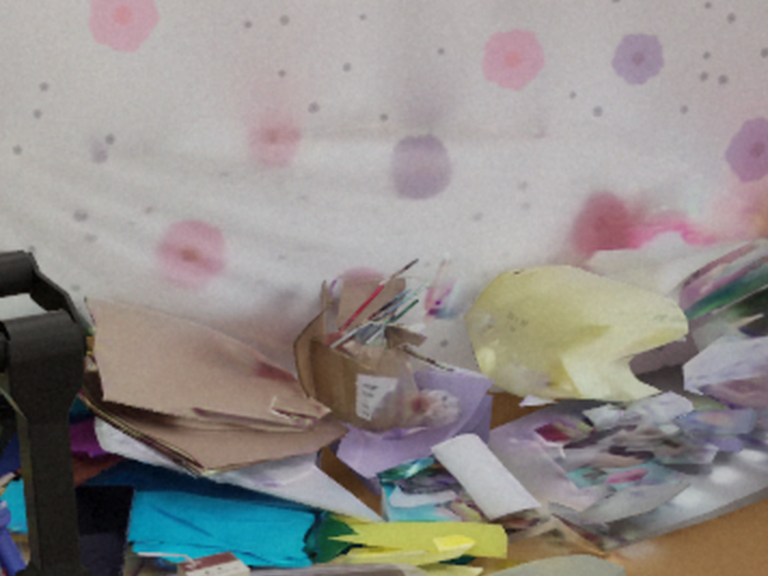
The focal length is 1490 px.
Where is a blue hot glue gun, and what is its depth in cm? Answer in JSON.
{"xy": [1, 544], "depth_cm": 165.1}
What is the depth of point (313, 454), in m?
1.838
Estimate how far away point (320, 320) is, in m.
1.941
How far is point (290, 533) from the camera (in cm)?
169.9
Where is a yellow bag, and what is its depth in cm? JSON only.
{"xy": [581, 331], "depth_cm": 196.6}
